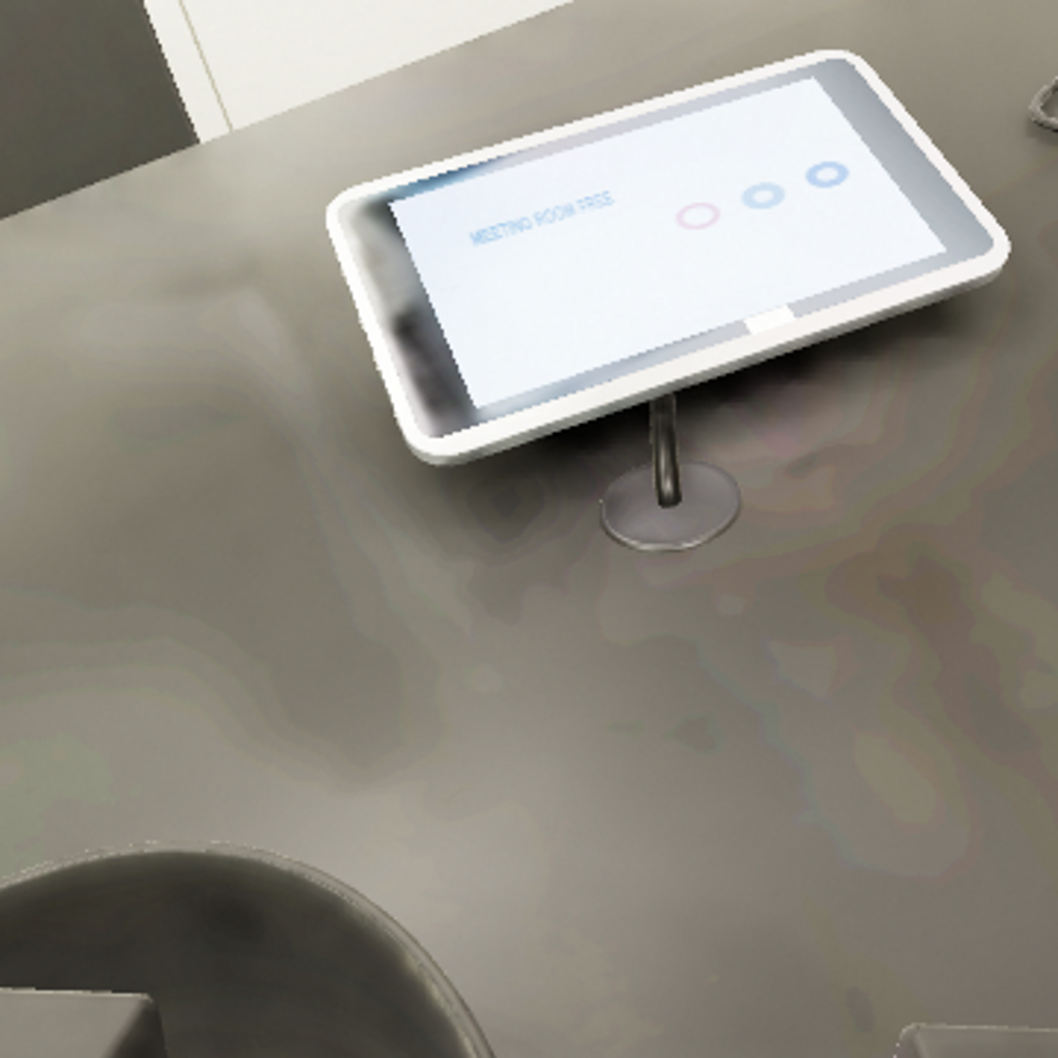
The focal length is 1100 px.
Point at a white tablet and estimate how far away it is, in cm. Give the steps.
Pixel: (595, 210)
Endpoints: (367, 338), (937, 149)
Size in pixels = sqrt((937 - 367)**2 + (338 - 149)**2) = 601 px
True size ~ 26.7 cm
Distance = focal length * true size / size in pixels = 1100 * 26.7 / 601 = 48.9 cm
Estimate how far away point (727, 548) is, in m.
0.395
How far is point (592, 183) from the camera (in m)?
0.488
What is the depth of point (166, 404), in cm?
54.8
